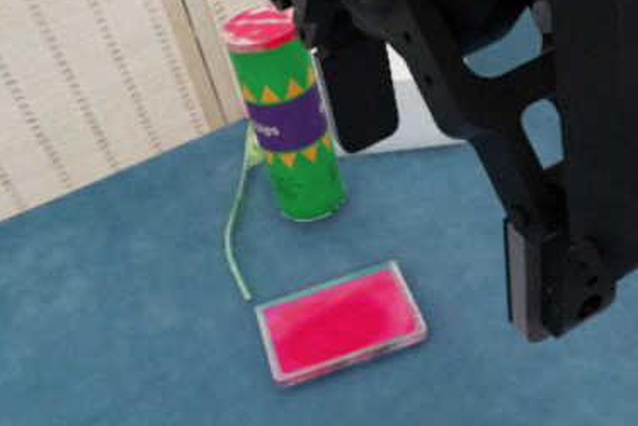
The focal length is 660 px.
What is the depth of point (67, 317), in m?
0.646
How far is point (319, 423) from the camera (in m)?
0.498
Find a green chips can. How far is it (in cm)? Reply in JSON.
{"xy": [269, 75], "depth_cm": 56.6}
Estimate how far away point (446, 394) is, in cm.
49.3
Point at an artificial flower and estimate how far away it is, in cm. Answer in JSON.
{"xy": [250, 149], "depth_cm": 78.3}
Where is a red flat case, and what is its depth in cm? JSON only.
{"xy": [315, 314], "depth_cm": 56.8}
